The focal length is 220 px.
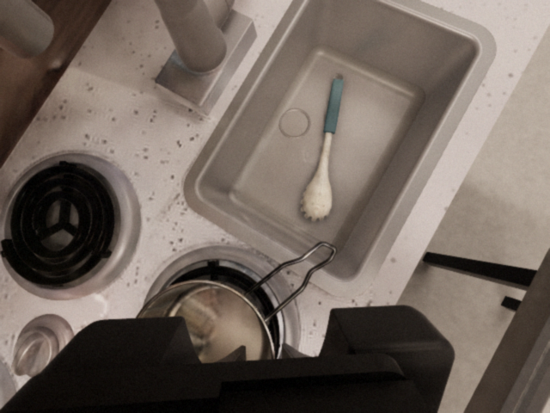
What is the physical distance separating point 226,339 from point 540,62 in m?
1.305

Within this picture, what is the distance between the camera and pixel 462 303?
718mm

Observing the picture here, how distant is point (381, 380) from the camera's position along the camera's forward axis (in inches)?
1.34

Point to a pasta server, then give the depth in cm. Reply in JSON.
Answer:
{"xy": [320, 188], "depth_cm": 23.9}

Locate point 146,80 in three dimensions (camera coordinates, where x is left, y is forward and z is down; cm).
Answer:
(12.7, 21.6, -12.4)

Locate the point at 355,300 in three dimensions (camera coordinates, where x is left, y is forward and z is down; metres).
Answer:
(-0.066, 0.179, 0.077)

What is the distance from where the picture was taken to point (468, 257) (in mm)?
731

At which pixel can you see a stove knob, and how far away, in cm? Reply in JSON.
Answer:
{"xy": [33, 346], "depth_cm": 18.0}

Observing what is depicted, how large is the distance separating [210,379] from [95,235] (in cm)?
20.9

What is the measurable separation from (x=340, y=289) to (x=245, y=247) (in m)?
0.087

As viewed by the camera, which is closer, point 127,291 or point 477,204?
point 127,291

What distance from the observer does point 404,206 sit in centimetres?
18.1

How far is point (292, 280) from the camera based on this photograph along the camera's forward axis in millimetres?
185

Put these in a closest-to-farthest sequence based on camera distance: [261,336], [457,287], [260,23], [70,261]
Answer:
[261,336]
[70,261]
[260,23]
[457,287]

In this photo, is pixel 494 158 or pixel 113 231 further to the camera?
pixel 494 158

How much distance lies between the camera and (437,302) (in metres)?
0.725

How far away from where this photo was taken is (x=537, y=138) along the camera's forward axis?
2.464ft

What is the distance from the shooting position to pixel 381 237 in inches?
7.08

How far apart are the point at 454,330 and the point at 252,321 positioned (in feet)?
2.857
